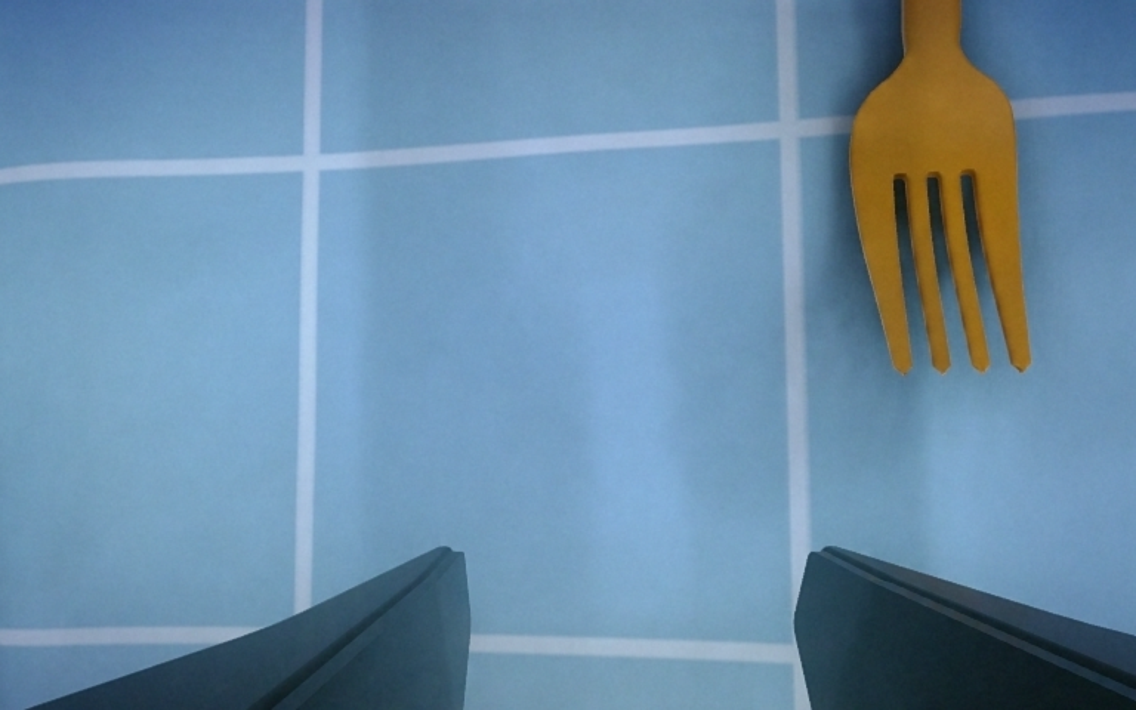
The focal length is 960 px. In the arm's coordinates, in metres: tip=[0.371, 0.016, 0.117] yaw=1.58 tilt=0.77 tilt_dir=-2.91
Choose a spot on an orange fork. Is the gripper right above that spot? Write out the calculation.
Orange fork: at (903, 135)
Going straight down, the gripper lands at: (686, 525)
Offset right in the picture: about 0.034 m
Offset up in the picture: about 0.059 m
Picture right, in the arm's axes = (cos(yaw), sin(yaw)) = (cos(1.58), sin(1.58)) = (-0.009, 1.000)
Picture up, in the arm's axes = (-sin(yaw), cos(yaw)) = (-1.000, -0.009)
Move = offset right * picture right + offset up * picture up = 0.034 * (-0.009, 1.000) + 0.059 * (-1.000, -0.009) = (-0.059, 0.033) m
New position = tip + move = (0.371, 0.016) + (-0.059, 0.033) = (0.312, 0.049) m
Length of the move = sqrt((-0.059)^2 + 0.033^2) = 0.068 m
Lined up (within 0.02 m)? 0.068 >= 0.02, so no
